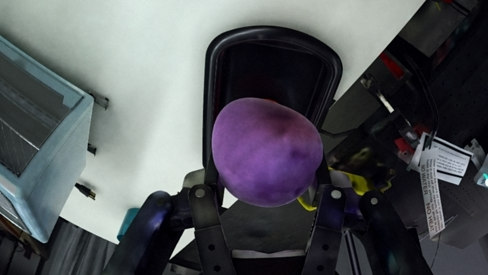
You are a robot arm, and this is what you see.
Query: What's the distance to the light blue toaster oven at pixel column 22, row 82 from the camera position in millimetres?
Result: 190
Query: lateral offset of the light blue toaster oven at pixel column 22, row 82 from the gripper fingers in millimetres? Positive means right.
Result: -319
